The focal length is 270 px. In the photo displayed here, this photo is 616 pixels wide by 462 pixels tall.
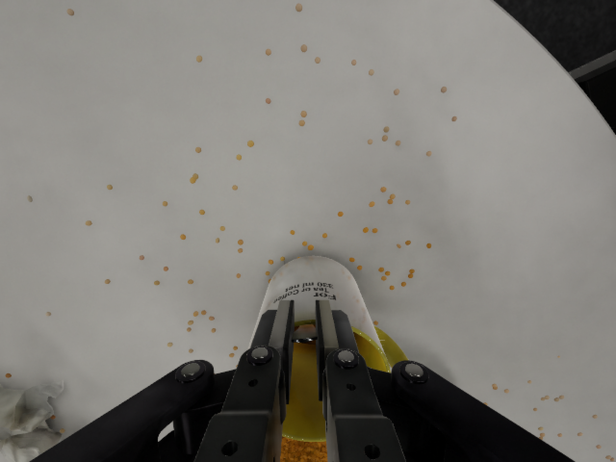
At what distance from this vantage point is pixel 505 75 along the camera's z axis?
0.630 ft

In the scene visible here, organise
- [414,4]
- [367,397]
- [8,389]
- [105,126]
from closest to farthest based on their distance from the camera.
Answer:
[367,397]
[414,4]
[105,126]
[8,389]

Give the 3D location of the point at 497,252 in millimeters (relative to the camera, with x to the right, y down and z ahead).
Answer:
(161, 18, 230)

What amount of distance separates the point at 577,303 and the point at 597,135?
0.478 ft

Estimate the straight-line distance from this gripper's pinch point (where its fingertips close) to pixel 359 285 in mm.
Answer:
122

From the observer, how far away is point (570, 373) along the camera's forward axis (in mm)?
267

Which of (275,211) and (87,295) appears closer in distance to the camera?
(275,211)

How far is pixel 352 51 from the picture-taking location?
18.8cm

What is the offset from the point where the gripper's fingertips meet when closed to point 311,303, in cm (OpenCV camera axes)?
(0.3, 0.0, 2.5)

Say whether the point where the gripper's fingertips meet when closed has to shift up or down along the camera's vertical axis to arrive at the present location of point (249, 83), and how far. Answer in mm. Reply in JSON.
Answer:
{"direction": "up", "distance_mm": 146}

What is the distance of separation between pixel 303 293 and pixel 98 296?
7.91 inches

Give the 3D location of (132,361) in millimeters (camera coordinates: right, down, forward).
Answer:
(-170, 126, 262)

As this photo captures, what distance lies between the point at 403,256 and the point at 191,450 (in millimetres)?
199

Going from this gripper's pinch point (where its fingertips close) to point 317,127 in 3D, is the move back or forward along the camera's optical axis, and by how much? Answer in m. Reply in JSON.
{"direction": "forward", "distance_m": 0.076}

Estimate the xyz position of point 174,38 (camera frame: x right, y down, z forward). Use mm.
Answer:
(-91, -131, 185)

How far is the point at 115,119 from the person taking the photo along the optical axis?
0.656ft

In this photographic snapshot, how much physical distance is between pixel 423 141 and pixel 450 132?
0.021 m

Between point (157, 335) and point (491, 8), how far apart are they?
367mm

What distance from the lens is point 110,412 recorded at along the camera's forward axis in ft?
0.205

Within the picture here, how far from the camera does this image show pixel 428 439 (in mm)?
75

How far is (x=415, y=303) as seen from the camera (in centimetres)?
24.4

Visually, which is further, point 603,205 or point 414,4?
point 603,205

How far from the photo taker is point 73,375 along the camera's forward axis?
0.267 m

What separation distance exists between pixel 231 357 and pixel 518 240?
10.88 inches

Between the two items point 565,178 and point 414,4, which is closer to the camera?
point 414,4

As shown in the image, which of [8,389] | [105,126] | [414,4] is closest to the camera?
[414,4]

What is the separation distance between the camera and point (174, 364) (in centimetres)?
26.3
